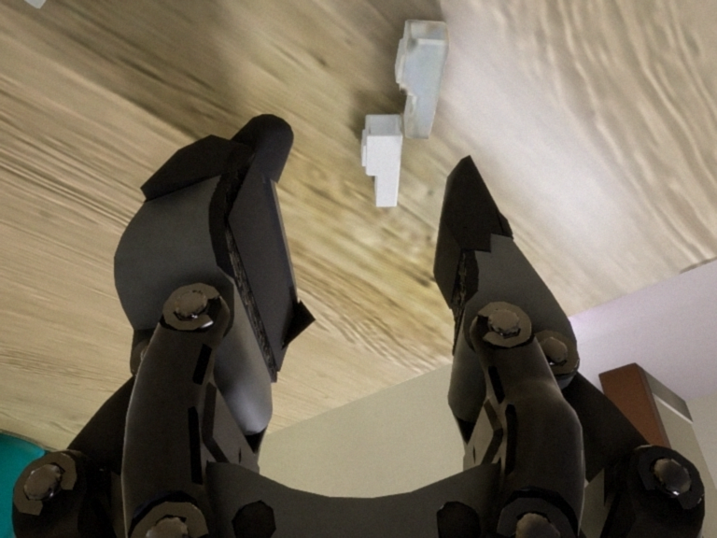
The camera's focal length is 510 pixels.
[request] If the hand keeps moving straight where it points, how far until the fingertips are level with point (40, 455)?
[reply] about 1.8 centimeters
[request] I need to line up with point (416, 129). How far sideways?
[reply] 1.2 centimeters to the right
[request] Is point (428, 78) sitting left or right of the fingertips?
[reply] right
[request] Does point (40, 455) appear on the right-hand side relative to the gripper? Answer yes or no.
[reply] no
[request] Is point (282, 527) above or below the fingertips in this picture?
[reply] below
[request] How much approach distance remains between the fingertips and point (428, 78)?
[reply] about 0.7 centimeters
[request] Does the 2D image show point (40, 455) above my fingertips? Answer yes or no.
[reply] no
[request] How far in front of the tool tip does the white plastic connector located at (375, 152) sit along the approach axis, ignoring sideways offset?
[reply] about 0.7 centimeters
